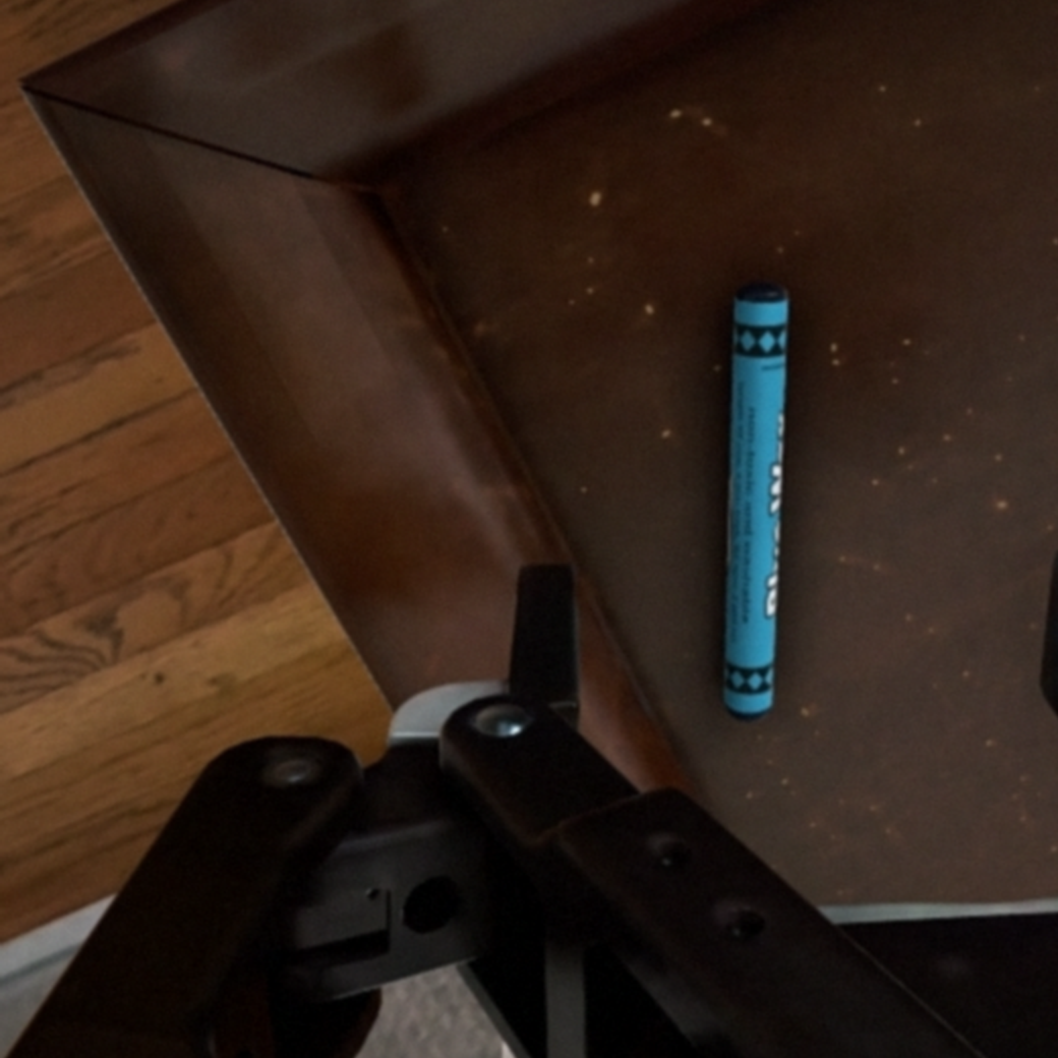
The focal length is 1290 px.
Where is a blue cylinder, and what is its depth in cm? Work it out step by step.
Position in the image: (743, 680)
Opposite edges: (746, 721), (762, 281)
Size in pixels = sqrt((762 - 746)^2 + (721 - 281)^2) = 440 px
Physical size ≈ 7.6 cm
Depth = focal length * physical size / size in pixels = 1290 * 7.6 / 440 = 22.3 cm
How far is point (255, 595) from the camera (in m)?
0.924
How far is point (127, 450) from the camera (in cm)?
88.3
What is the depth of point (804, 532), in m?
0.222
